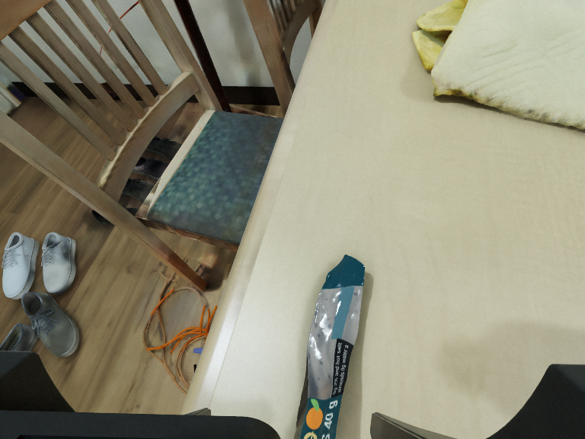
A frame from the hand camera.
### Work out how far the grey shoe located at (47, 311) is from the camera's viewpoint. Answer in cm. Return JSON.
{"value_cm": 109.4}

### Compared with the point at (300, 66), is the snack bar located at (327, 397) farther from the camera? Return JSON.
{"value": false}

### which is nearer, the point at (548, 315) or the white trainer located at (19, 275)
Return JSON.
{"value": "point at (548, 315)"}

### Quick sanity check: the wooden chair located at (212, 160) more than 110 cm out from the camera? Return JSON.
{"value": false}

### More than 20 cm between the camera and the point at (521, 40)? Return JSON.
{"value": true}

